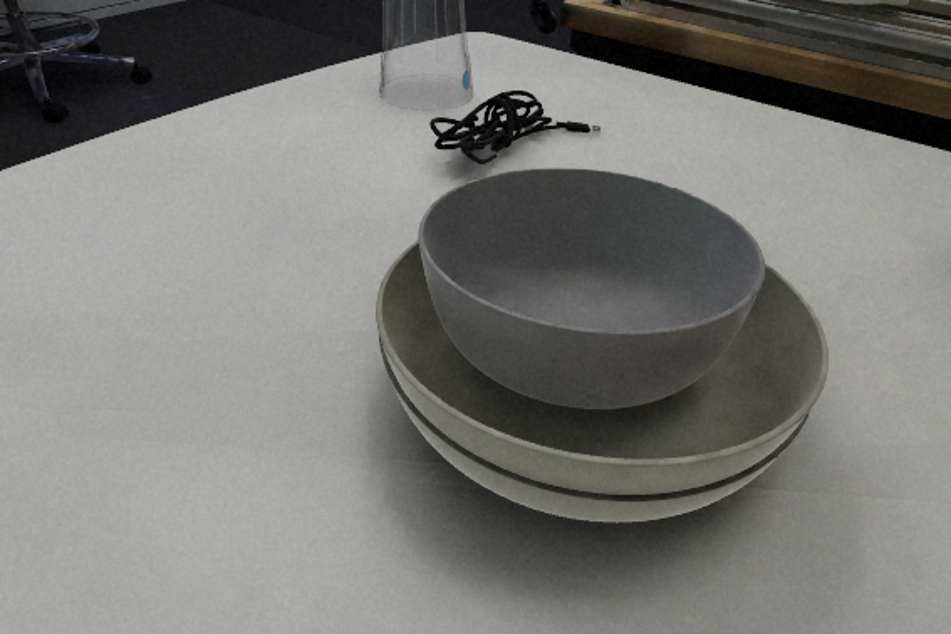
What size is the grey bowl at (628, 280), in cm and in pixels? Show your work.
True size: about 15.5 cm
Edges: (429, 288), (759, 288)
Size in the image = 759 - 429 = 330 px
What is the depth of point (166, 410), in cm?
31.9
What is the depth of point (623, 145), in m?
0.600
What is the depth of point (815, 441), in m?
0.329
